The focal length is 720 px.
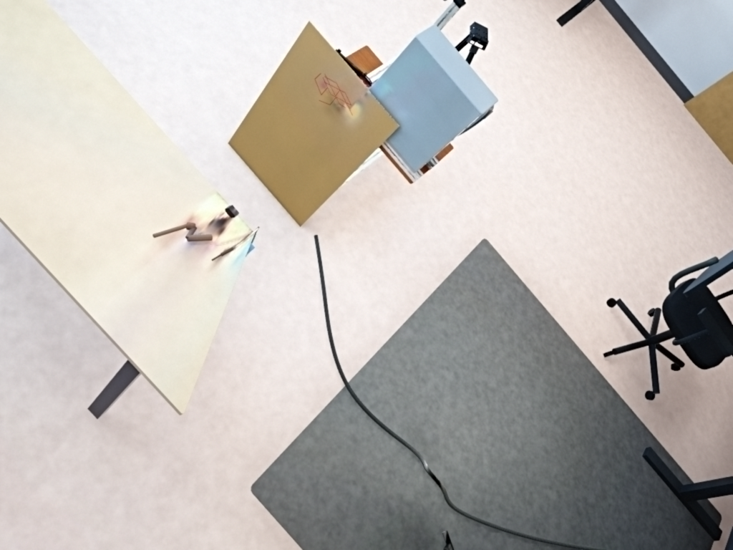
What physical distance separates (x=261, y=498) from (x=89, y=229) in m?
1.303

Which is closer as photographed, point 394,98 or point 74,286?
point 74,286

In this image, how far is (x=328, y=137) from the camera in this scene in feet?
9.979

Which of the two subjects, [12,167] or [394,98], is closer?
[12,167]

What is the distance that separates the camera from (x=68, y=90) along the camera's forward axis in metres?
2.335

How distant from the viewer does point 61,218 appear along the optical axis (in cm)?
215.8

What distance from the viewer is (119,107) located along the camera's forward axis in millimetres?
2405

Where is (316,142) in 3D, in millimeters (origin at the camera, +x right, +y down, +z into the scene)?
(-217, -571, 3103)

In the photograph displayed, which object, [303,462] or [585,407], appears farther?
[585,407]

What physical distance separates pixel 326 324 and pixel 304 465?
0.653 metres

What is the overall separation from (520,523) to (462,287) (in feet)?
3.998

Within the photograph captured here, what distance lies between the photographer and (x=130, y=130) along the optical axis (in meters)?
2.393

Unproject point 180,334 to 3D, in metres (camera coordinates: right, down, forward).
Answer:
(-0.568, 0.183, 2.206)

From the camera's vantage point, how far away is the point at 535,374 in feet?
12.763

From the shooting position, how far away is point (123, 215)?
226.3cm

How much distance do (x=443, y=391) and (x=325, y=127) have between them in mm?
1403

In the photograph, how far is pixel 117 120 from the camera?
93.83 inches
